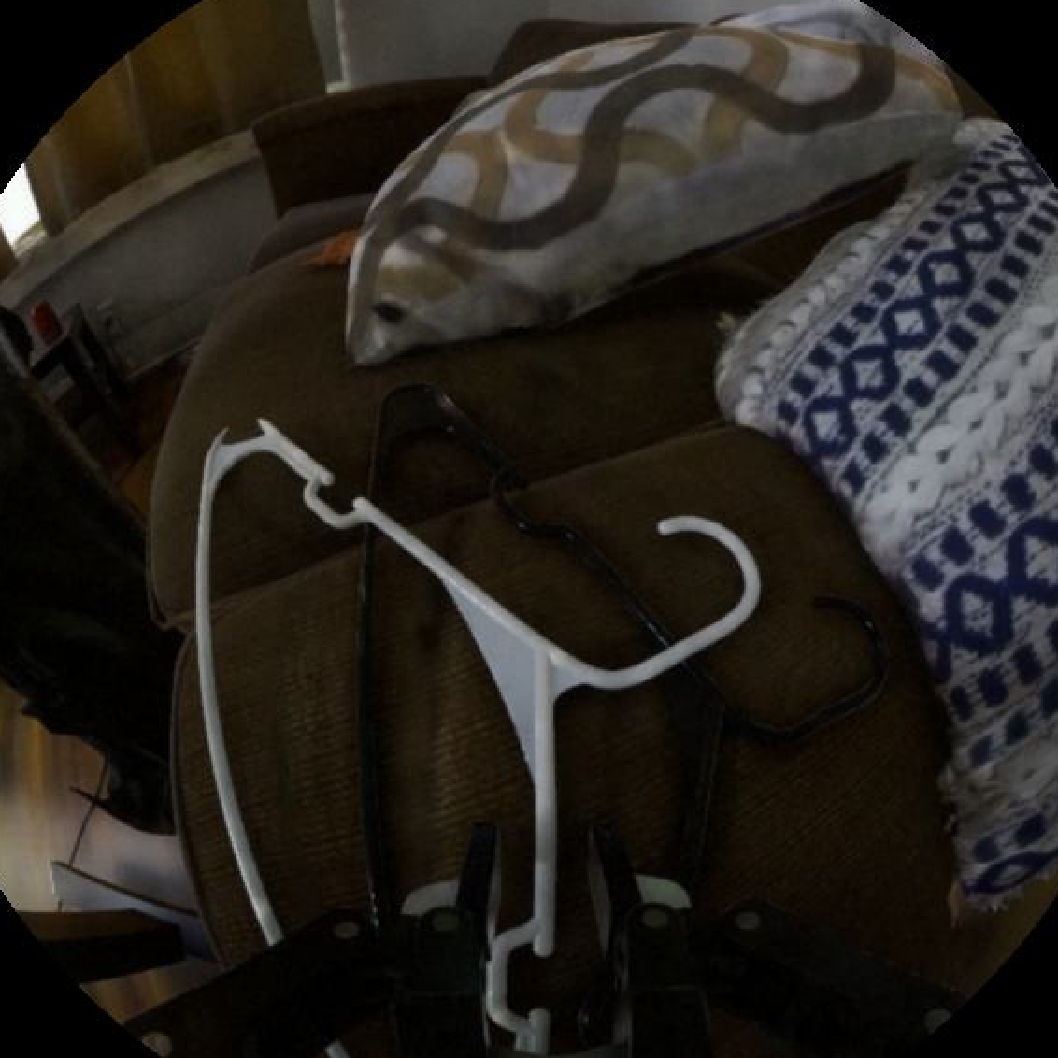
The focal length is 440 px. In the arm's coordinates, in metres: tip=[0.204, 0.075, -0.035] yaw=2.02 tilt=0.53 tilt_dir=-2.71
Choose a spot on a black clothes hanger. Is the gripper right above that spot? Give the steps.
Black clothes hanger: pixel (694, 724)
Going straight down, the gripper lands at: (544, 843)
Offset right in the image ≈ 0.056 m
Offset up in the image ≈ 0.037 m
Image right, in the arm's axes = (cos(yaw), sin(yaw)) = (cos(2.02), sin(2.02)) = (-0.434, 0.901)
Image up, in the arm's axes = (-sin(yaw), cos(yaw)) = (-0.901, -0.434)
Move = offset right * image right + offset up * image up = 0.056 * (-0.434, 0.901) + 0.037 * (-0.901, -0.434) = (-0.058, 0.034) m
New position = tip + move = (0.204, 0.075) + (-0.058, 0.034) = (0.146, 0.109) m
Length of the move = sqrt((-0.058)^2 + 0.034^2) = 0.067 m
Lined up (within 0.02 m)? 0.067 >= 0.02, so no
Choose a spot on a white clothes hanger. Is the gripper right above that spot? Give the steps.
White clothes hanger: pixel (548, 675)
Going straight down, the gripper lands at: (544, 843)
Offset right in the image ≈ 0.002 m
Offset up in the image ≈ 0.058 m
Image right, in the arm's axes = (cos(yaw), sin(yaw)) = (cos(2.02), sin(2.02)) = (-0.434, 0.901)
Image up, in the arm's axes = (-sin(yaw), cos(yaw)) = (-0.901, -0.434)
Move = offset right * image right + offset up * image up = 0.002 * (-0.434, 0.901) + 0.058 * (-0.901, -0.434) = (-0.053, -0.023) m
New position = tip + move = (0.204, 0.075) + (-0.053, -0.023) = (0.151, 0.052) m
Length of the move = sqrt((-0.053)^2 + (-0.023)^2) = 0.058 m
Lined up (within 0.02 m)? 0.058 >= 0.02, so no
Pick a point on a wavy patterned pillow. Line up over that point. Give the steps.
Wavy patterned pillow: pixel (694, 157)
Going straight down, the gripper lands at: (544, 843)
Offset right in the image ≈ 0.087 m
Offset up in the image ≈ 0.288 m
Image right, in the arm's axes = (cos(yaw), sin(yaw)) = (cos(2.02), sin(2.02)) = (-0.434, 0.901)
Image up, in the arm's axes = (-sin(yaw), cos(yaw)) = (-0.901, -0.434)
Move = offset right * image right + offset up * image up = 0.087 * (-0.434, 0.901) + 0.288 * (-0.901, -0.434) = (-0.297, -0.047) m
New position = tip + move = (0.204, 0.075) + (-0.297, -0.047) = (-0.093, 0.028) m
Length of the move = sqrt((-0.297)^2 + (-0.047)^2) = 0.301 m
Lined up before moving (within 0.02 m)? 0.301 >= 0.02, so no
